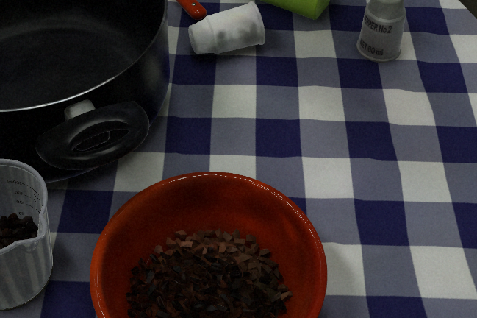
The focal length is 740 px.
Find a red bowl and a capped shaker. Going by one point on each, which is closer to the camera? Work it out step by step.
Red bowl: at (281, 218), depth ≈ 55.2 cm
Capped shaker: at (385, 38), depth ≈ 72.3 cm
Depths: 55.2 < 72.3
Closer: red bowl
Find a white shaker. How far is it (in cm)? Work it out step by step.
Position in the image: (206, 39)
Edges: (190, 39), (263, 21)
Apparent span = √((263 − 190)² + (39 − 21)²) = 75 px
Actual span ≈ 7.4 cm
Distance from the camera = focal length × actual span ÷ apparent span = 740 × 7.4 ÷ 75 = 73.0 cm
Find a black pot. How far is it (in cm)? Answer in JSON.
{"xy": [1, 11], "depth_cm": 76.5}
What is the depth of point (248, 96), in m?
0.71
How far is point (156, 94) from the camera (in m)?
0.64
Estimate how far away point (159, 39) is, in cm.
61.3
